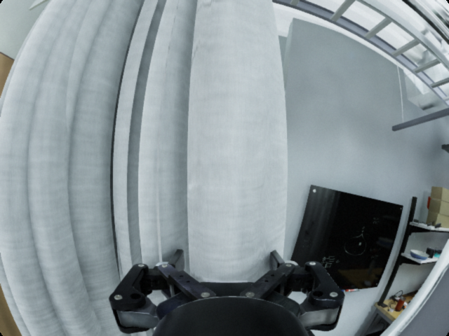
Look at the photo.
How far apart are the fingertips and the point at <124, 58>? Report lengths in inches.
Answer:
approx. 11 in
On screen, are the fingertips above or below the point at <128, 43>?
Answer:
below
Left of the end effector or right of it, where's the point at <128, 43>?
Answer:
left
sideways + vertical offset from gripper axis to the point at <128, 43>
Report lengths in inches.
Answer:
left by 6 in, then up by 11 in
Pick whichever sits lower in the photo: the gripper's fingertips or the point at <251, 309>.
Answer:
the point at <251, 309>
